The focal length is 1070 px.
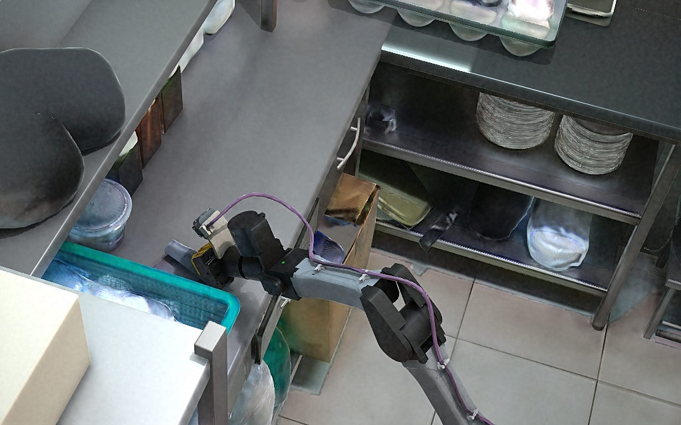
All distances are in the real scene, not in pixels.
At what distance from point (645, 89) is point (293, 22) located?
0.829 m

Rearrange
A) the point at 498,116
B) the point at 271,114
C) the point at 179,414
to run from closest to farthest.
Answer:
the point at 179,414 < the point at 271,114 < the point at 498,116

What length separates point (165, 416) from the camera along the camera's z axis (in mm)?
1109

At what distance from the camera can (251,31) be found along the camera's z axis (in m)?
2.483

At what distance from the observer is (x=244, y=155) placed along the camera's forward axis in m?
2.233

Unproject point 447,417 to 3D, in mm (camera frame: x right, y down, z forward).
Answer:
(172, 328, 1714)

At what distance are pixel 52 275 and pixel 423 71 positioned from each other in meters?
1.039

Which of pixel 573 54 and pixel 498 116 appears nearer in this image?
pixel 573 54

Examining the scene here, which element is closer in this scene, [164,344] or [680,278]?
[164,344]

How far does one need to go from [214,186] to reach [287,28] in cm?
51.7

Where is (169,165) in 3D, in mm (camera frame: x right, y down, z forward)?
(-350, -96, 2198)

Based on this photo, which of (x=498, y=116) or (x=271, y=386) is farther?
(x=498, y=116)

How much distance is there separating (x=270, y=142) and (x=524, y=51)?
644 millimetres

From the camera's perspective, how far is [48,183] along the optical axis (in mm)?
1617

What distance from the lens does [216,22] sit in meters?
2.414

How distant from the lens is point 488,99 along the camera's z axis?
2699 millimetres

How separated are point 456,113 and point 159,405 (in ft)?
6.129

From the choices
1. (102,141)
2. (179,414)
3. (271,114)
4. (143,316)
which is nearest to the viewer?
(179,414)

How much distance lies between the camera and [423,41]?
8.251ft

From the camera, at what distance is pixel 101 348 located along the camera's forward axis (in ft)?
3.790

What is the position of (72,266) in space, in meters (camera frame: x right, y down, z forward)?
(-0.470, 0.095, 1.882)

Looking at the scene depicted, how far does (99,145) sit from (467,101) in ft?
4.457

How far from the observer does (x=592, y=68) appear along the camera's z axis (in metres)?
2.500
